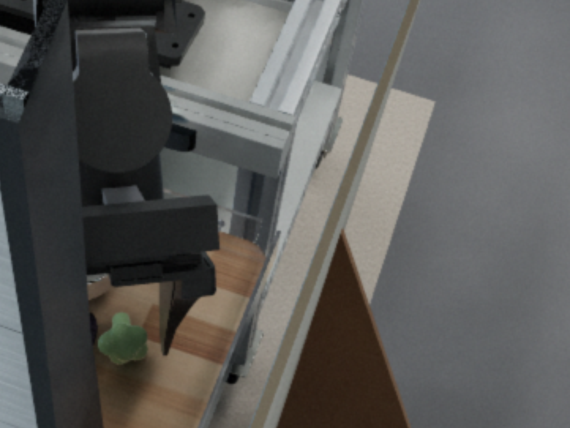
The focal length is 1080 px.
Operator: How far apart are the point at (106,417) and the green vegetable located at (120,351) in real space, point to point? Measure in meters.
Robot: 0.05 m
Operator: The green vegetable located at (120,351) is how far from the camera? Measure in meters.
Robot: 0.72 m
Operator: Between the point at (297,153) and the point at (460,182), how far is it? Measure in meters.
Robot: 0.35 m
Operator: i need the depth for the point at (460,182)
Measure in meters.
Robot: 1.56 m
